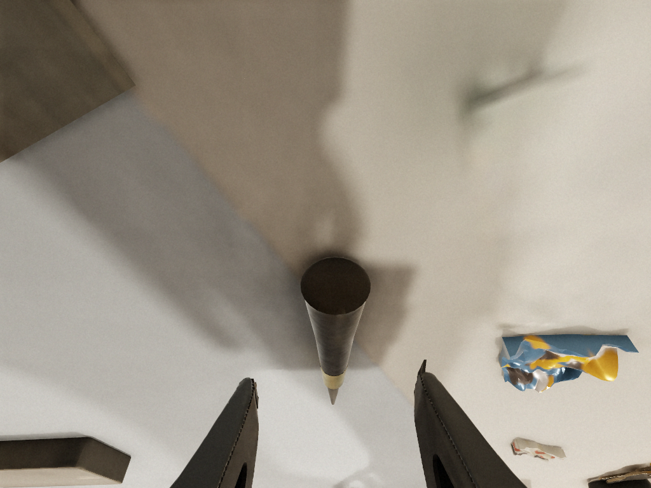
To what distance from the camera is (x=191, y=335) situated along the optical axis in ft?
0.419

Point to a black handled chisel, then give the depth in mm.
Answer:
(335, 288), 88 mm

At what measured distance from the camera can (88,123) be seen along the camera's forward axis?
0.069m

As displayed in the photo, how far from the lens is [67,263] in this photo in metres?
0.099

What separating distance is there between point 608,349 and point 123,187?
0.168 metres

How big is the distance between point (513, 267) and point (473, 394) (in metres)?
0.097

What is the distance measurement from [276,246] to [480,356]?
0.100 metres

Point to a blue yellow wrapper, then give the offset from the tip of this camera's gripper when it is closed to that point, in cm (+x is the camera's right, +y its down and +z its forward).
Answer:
(520, 357), offset (7.2, 0.1, 3.1)

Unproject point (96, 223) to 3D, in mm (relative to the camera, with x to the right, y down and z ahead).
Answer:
(-59, -5, 88)

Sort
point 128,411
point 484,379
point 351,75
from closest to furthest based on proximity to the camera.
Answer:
point 351,75 → point 484,379 → point 128,411

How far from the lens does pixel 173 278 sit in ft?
0.341

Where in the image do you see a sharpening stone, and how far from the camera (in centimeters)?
[84,469], 21.1 centimeters

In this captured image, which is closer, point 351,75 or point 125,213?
point 351,75

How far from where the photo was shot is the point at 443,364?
144mm

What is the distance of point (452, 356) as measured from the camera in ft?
0.456

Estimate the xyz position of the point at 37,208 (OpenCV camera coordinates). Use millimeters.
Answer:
(-71, -9, 84)

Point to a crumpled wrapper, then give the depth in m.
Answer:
(521,449), 0.213 m

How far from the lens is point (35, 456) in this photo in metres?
0.214

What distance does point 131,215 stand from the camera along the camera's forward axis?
8.6 centimetres

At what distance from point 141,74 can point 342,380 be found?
0.121 metres

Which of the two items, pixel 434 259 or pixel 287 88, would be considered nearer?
pixel 287 88
